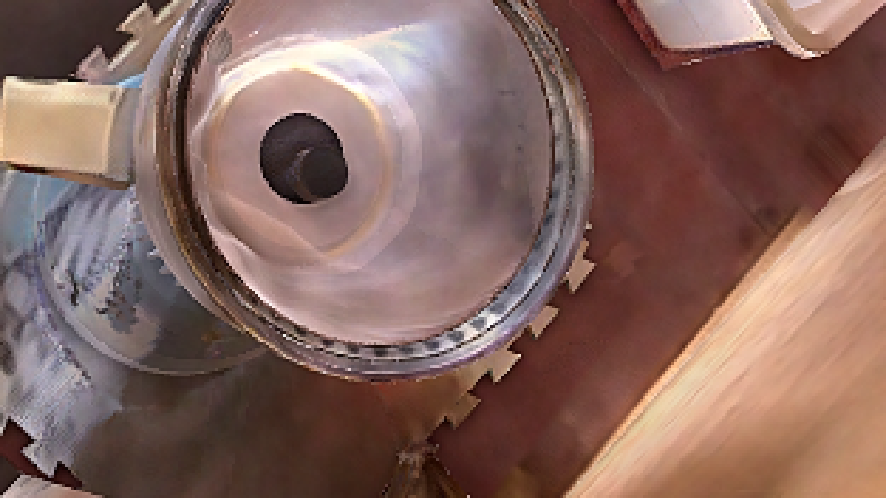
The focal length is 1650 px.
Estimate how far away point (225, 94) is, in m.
1.241
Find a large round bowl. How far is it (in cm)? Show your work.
Location: (457, 80)
Edge pixels: (183, 142), (554, 142)
Apparent size = 554 − 183 = 371 px
Real size ≈ 27.1 cm
Distance = focal length × real size ÷ apparent size = 1650 × 27.1 ÷ 371 = 120.5 cm
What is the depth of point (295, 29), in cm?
124.1
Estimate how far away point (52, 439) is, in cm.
158.4
